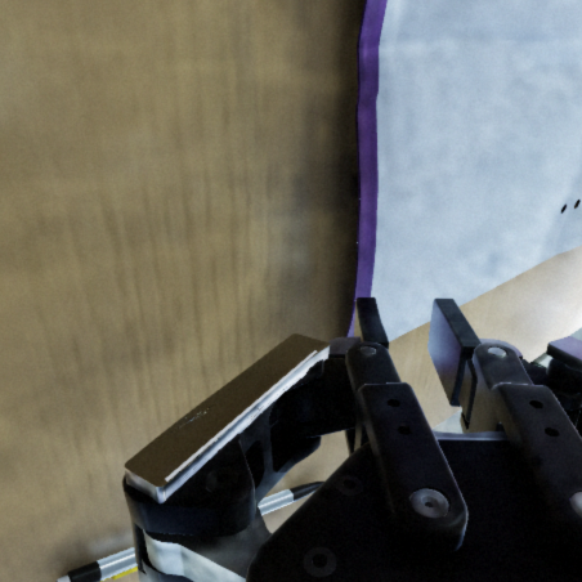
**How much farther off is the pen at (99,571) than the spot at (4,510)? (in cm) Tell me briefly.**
Approximately 2.7 centimeters.

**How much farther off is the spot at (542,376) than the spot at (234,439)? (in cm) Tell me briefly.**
Approximately 2.8 centimeters.

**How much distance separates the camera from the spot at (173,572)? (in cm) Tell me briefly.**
It's roughly 8.4 centimeters from the lens.

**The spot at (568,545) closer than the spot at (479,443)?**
yes

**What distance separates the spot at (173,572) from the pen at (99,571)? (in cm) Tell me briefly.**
About 12.9 centimeters, straight-line.

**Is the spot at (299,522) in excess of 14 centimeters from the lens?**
no

